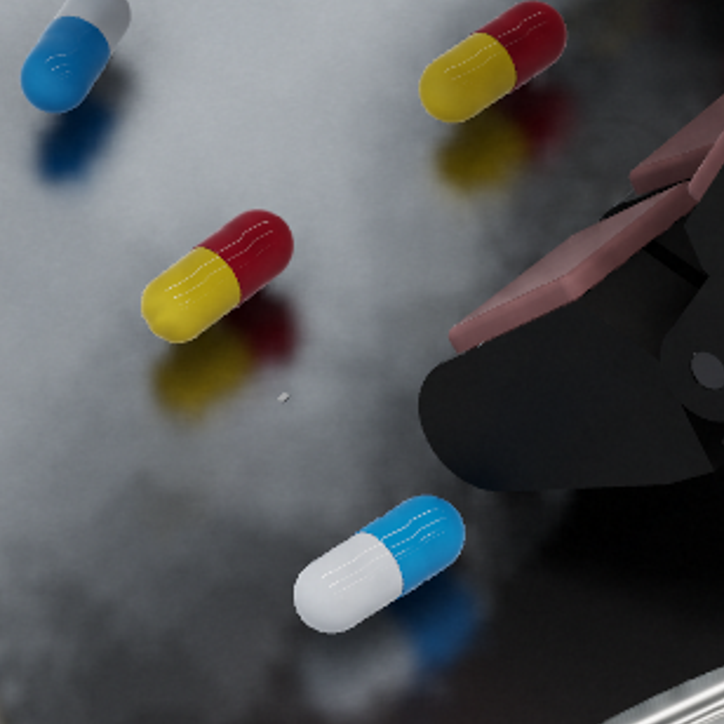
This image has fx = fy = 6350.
How far apart are the surface at (123, 687) and the surface at (356, 466) in real space, point to point in centimetres? No need to be exact. 4 centimetres
What is the distance between the camera and the blue white capsule at (386, 577) in centimetres? No need to be exact. 61 centimetres
Give the depth of the red yellow capsule at (168, 309) relative to the camera. Report lengths in centimetres. No need to be exact. 64 centimetres
